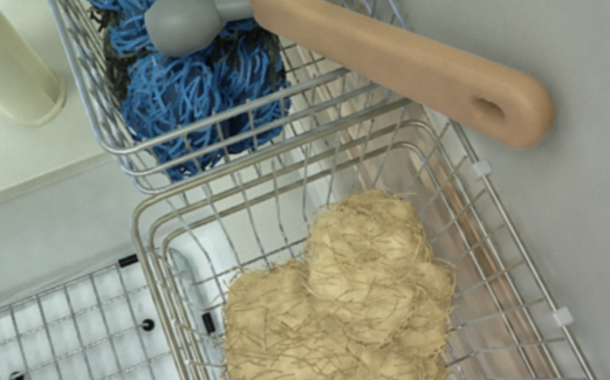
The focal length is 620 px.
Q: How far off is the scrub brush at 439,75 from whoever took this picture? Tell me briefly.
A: 153 mm.
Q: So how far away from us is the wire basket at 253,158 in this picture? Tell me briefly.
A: It's roughly 185 mm from the lens.
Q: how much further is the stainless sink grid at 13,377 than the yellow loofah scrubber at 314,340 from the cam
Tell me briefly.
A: 375 mm more distance.
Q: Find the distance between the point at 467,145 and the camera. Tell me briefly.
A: Close to 188 mm.
